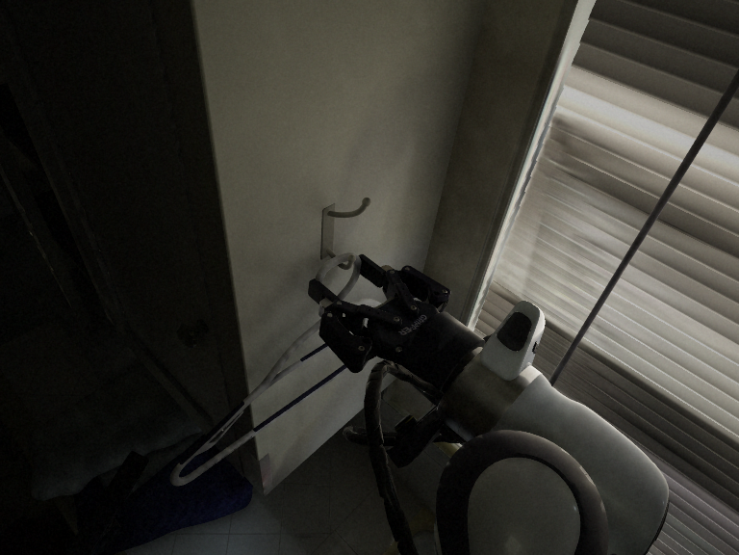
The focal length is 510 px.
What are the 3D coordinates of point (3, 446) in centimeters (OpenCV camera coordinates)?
(-110.1, 50.8, 153.4)

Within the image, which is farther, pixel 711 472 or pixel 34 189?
pixel 34 189

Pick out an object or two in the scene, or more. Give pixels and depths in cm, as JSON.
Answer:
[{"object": "white hanger", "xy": [267, 381], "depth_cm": 55.4}]

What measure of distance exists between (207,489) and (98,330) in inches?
16.31

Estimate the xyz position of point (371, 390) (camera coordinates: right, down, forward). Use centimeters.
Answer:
(0.2, 7.2, 32.3)

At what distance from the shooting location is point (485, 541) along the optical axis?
0.280 m

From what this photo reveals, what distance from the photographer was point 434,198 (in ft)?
2.179

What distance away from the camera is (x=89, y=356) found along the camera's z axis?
42.32 inches

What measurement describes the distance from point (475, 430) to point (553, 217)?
0.910 ft

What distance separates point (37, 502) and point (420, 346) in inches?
75.95

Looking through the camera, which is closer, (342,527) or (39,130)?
(39,130)

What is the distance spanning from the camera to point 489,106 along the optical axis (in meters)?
0.561

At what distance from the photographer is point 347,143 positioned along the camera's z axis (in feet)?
1.527

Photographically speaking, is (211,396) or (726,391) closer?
(726,391)

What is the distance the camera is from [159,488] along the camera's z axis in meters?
1.034

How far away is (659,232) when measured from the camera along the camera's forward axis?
0.502m

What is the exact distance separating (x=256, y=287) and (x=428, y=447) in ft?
2.183

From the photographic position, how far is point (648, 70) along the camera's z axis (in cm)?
44.3
